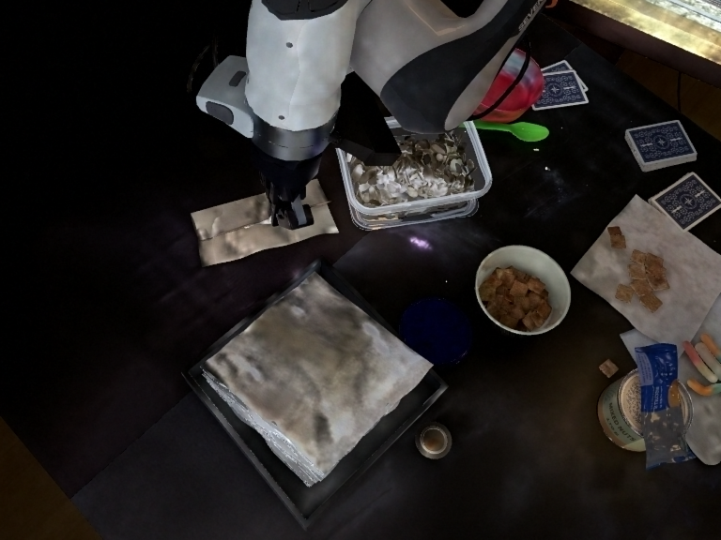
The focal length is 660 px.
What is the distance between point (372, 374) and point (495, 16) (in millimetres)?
370

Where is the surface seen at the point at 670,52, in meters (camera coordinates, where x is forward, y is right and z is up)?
(1.127, 0.528, 0.370)

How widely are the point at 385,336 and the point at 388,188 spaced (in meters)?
0.214

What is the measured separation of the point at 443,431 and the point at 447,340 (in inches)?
4.42

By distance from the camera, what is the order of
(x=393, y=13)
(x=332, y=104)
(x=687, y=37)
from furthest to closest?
(x=687, y=37)
(x=332, y=104)
(x=393, y=13)

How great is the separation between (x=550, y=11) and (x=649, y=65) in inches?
39.68

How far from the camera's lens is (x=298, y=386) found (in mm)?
692

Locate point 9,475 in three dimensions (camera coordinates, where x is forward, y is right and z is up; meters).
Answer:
(1.404, -0.744, -0.437)

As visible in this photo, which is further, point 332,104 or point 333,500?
point 333,500

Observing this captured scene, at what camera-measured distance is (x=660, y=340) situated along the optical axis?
828mm

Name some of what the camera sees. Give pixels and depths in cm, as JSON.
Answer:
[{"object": "napkin", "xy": [326, 382], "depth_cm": 69.8}, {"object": "blue packet", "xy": [659, 382], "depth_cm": 73.6}, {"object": "serviette", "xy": [686, 272], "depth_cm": 87.2}]

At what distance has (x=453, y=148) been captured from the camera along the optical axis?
2.917 ft

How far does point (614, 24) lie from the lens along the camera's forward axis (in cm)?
113.4

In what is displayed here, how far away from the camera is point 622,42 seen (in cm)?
115.4

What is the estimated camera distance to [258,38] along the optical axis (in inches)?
20.48

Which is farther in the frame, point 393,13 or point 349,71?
point 349,71

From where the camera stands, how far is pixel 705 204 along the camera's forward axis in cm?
91.7

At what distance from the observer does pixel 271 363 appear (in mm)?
698
